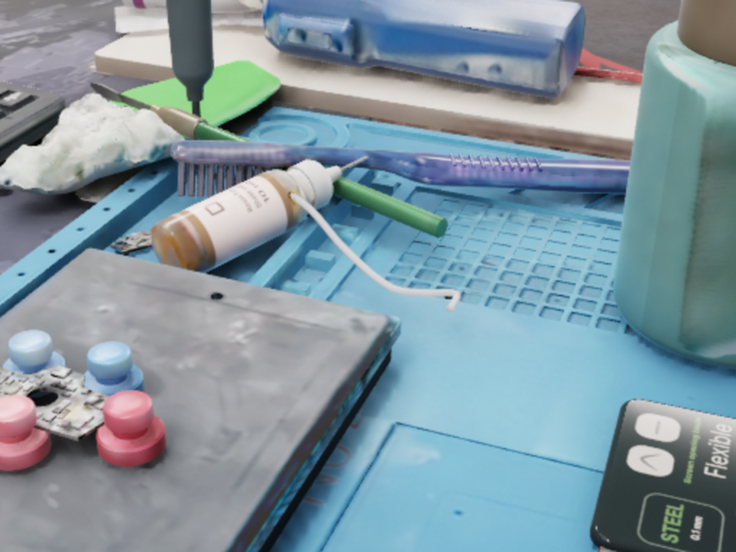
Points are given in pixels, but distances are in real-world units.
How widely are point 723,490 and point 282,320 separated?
0.112 m

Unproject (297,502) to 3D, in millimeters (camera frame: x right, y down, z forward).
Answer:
(-15, 48, 240)

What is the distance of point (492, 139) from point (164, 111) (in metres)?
0.124

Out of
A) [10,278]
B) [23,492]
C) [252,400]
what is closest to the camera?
[23,492]

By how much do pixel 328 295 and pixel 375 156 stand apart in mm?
63

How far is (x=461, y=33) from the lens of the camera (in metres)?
0.432

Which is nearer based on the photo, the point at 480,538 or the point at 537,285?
the point at 480,538

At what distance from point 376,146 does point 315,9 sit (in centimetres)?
7.4

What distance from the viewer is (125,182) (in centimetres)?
36.5

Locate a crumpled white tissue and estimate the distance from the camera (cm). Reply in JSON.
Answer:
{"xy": [104, 151], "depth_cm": 35.7}

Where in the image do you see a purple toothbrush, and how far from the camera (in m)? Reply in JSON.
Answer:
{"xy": [457, 166], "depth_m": 0.360}

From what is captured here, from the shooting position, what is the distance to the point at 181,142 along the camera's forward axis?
354 millimetres

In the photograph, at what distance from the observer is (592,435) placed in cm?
26.6

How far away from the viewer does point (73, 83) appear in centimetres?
46.9

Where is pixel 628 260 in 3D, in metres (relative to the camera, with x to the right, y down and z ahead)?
(0.069, -0.004, 0.299)

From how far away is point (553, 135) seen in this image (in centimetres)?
41.8

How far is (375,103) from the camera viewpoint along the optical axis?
1.444ft

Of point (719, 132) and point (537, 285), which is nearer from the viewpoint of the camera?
point (719, 132)

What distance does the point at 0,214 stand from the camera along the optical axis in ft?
1.189
